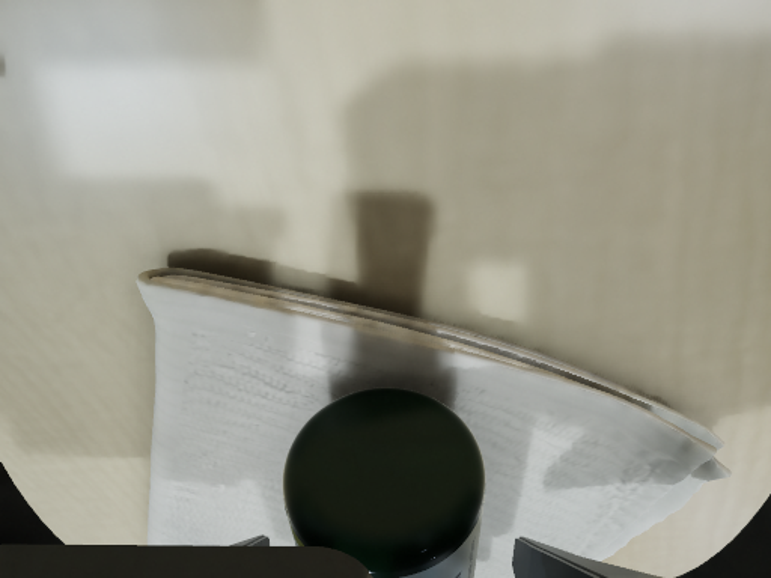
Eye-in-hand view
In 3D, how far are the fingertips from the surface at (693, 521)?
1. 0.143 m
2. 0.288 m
1
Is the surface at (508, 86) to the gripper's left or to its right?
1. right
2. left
1
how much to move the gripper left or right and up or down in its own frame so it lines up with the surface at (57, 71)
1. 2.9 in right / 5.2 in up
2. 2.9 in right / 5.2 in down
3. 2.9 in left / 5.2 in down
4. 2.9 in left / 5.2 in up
4
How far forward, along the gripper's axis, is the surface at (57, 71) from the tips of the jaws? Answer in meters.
0.008 m.
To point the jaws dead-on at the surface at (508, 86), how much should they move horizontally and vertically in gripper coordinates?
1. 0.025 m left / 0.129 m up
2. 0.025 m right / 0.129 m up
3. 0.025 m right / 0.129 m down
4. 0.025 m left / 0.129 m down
2
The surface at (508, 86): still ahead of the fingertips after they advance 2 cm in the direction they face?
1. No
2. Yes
1
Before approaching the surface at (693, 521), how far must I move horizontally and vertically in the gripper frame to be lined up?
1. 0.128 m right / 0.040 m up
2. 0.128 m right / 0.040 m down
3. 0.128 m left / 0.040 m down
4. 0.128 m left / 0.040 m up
2
